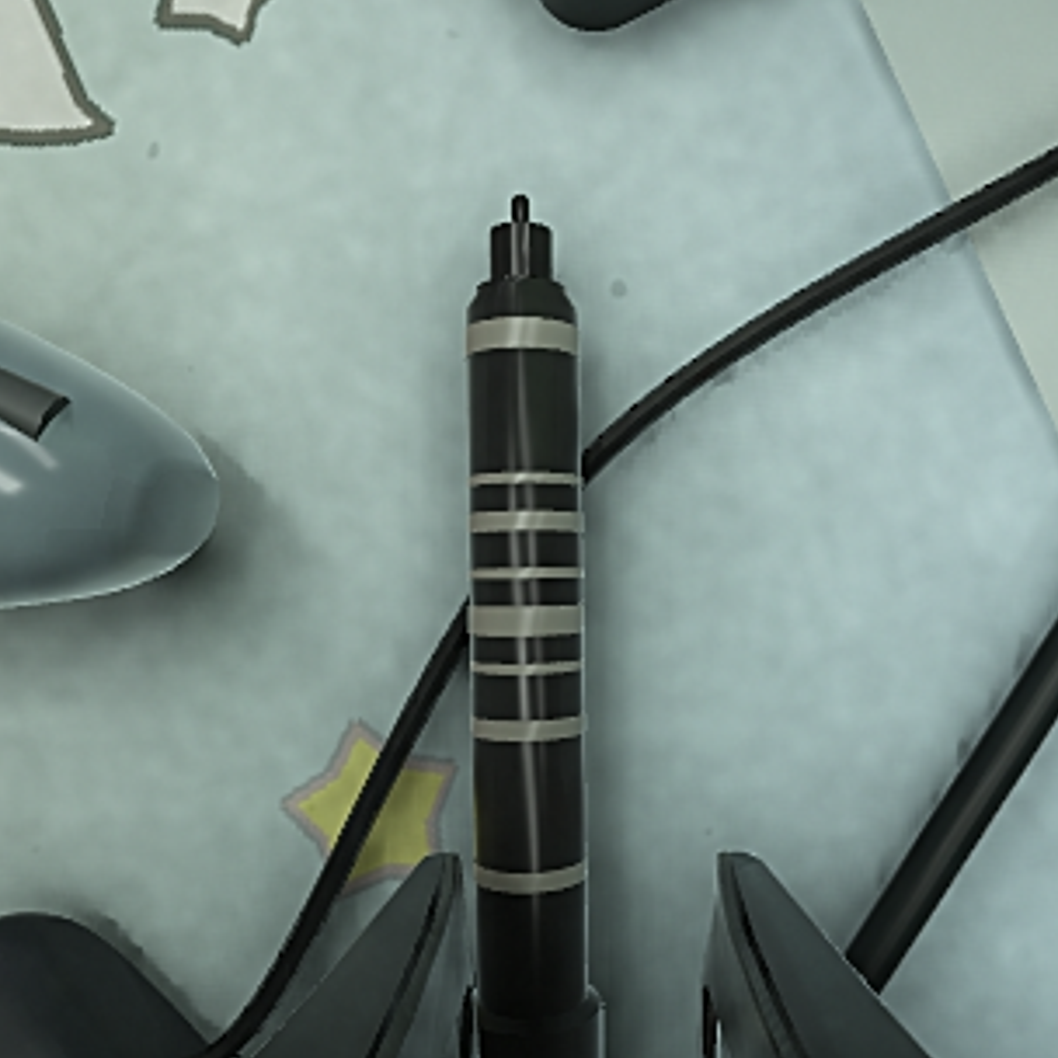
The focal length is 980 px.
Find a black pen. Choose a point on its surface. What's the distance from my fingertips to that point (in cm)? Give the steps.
Where the fingertips would meet: pixel (582, 911), depth ≈ 9.6 cm
Black pen: pixel (523, 1056), depth ≈ 10.2 cm
Forward = object depth - fingertip depth = 10.2 - 9.6 = 0.6 cm
Right of the fingertips ≈ -0.6 cm
Down from the fingertips ≈ 1.7 cm
Distance = sqrt(forward^2 + right^2 + down^2) = sqrt(0.6^2 + (-0.6)^2 + 1.7^2) = 1.9 cm
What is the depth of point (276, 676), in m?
0.120
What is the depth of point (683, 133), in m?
0.119
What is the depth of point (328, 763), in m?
0.120
